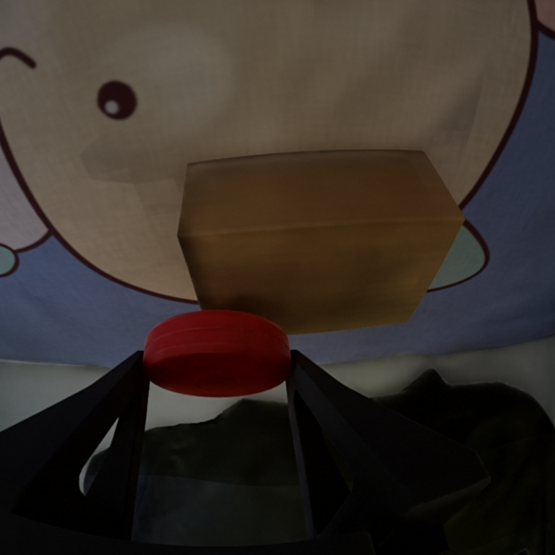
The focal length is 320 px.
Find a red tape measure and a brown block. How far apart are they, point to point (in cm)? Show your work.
Red tape measure: at (261, 362), depth ≈ 9.2 cm
Brown block: at (252, 253), depth ≈ 9.1 cm
Offset in the image plane ≈ 3.2 cm
Depth offset = 9.2 - 9.1 = 0.1 cm
Distance = √(offset in the image plane² + depth offset²) = √(3.2² + 0.1²) = 3.2 cm
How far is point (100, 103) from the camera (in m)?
0.085
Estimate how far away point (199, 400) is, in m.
0.233
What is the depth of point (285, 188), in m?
0.091
